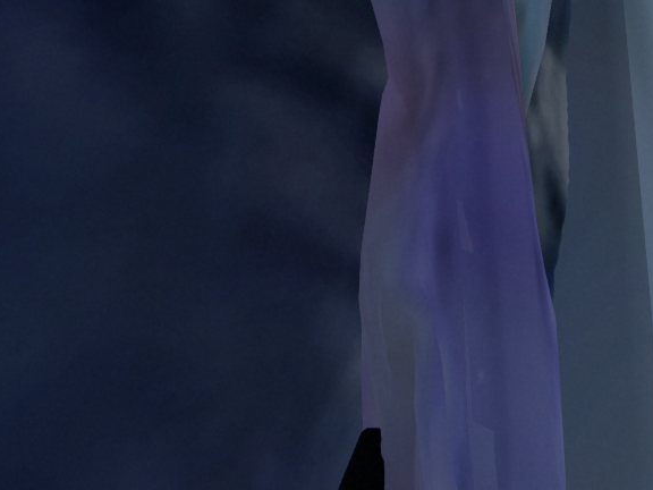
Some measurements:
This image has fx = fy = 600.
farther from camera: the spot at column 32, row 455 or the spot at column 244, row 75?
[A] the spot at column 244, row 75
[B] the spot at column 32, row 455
[A] the spot at column 244, row 75
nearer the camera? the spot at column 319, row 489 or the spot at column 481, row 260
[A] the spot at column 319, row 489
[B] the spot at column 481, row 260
[B] the spot at column 481, row 260
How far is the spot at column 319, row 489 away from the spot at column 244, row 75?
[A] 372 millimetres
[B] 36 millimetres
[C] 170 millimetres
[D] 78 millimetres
[C] 170 millimetres
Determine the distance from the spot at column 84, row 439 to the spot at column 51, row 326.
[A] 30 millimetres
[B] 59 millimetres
[A] 30 millimetres
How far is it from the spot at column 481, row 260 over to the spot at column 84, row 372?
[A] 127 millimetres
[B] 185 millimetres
[A] 127 millimetres
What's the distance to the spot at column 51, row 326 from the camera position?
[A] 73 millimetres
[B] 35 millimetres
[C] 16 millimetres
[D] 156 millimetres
[D] 156 millimetres
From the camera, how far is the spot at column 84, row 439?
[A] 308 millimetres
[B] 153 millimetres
[B] 153 millimetres
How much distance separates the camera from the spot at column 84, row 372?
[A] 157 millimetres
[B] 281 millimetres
[A] 157 millimetres
